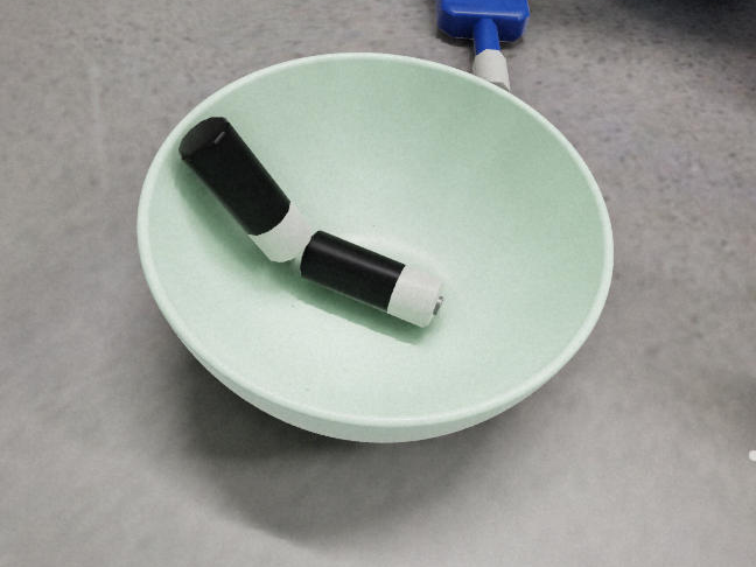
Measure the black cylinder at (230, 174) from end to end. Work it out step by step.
Actual size ≈ 4.6 cm
Edges: (193, 126), (295, 256)
Size in pixels = √((295 − 193)² + (256 − 126)²) = 165 px
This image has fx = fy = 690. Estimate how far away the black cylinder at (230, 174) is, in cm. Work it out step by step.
Distance from the camera = focal length × actual size ÷ size in pixels = 690 × 4.6 ÷ 165 = 19.2 cm
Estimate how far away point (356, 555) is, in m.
0.19
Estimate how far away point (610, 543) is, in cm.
20.3
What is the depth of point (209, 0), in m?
0.30
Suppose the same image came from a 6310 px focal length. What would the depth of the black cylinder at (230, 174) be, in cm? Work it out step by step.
Distance from the camera = focal length × actual size ÷ size in pixels = 6310 × 4.6 ÷ 165 = 175.9 cm
